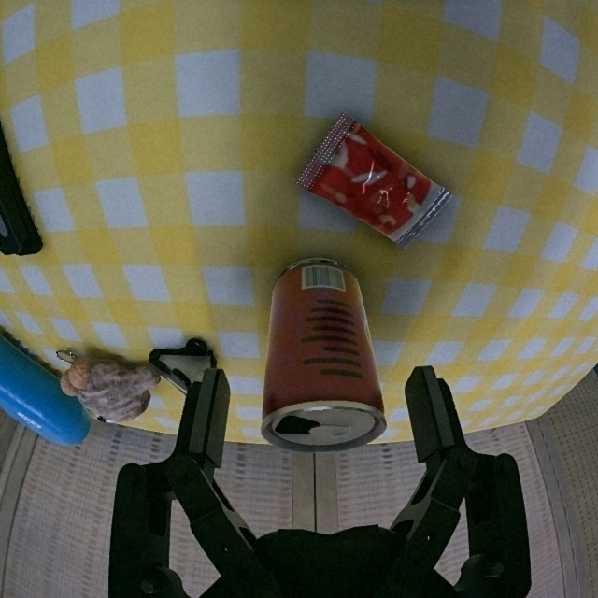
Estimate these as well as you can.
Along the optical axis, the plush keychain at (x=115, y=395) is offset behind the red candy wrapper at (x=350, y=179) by 3.6 inches.
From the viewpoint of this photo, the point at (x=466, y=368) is 9.3 inches away.
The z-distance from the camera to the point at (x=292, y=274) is 5.9 inches.
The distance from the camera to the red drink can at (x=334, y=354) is 4.3 inches.
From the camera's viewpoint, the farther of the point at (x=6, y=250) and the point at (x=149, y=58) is the point at (x=6, y=250).
